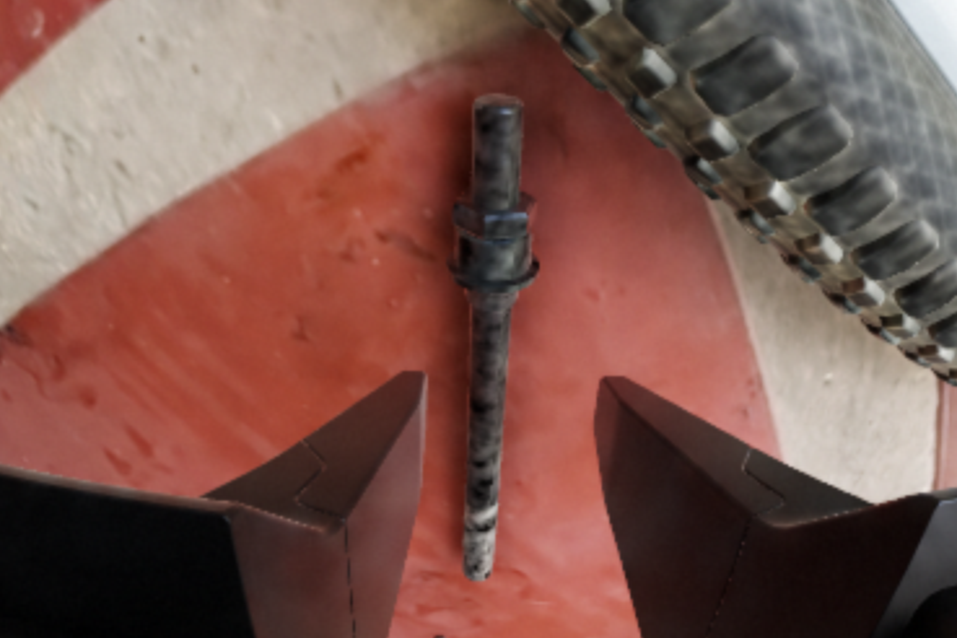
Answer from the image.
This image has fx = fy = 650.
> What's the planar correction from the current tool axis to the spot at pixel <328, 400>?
4.2 centimetres left / 2.5 centimetres down.
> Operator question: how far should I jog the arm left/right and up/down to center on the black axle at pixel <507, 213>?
0.1 centimetres left / 2.8 centimetres up.
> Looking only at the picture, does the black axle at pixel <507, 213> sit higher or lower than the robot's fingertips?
Higher.
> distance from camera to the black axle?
Around 11.7 centimetres.
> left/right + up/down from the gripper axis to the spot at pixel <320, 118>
3.7 centimetres left / 4.5 centimetres up.
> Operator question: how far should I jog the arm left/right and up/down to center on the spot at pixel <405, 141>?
2.0 centimetres left / 4.0 centimetres up.
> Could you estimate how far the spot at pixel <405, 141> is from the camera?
Around 12.7 centimetres.
